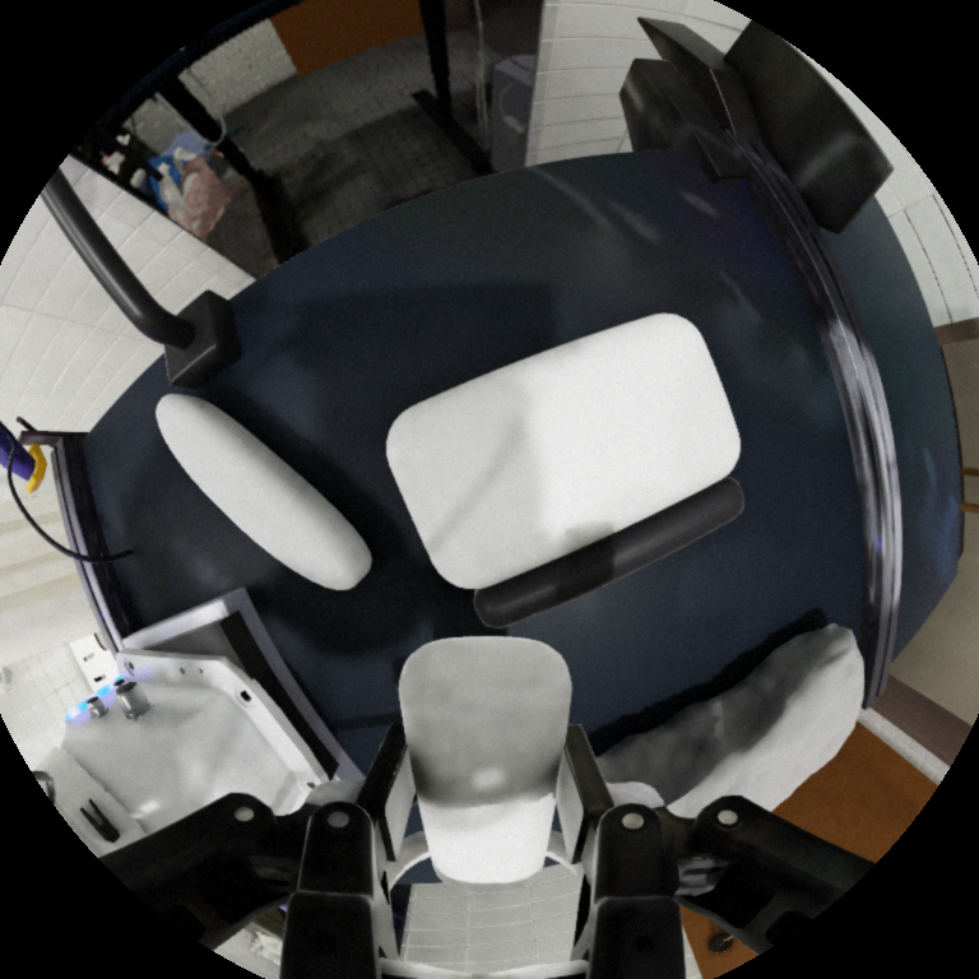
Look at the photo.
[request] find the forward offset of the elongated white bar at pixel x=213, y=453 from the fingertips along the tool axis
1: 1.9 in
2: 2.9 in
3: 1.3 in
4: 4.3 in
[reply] 2
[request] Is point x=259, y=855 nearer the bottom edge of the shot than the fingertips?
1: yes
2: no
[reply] 1
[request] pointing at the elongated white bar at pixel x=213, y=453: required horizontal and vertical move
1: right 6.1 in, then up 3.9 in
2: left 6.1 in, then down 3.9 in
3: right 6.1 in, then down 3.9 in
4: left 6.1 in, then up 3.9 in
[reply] 4
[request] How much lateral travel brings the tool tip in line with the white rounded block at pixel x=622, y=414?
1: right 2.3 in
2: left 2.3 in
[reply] 1
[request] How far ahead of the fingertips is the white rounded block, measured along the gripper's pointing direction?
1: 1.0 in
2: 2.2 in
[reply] 2
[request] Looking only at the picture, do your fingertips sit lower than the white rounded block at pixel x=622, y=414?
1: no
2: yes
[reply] 2
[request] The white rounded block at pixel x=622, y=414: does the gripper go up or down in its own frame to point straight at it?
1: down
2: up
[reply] 2
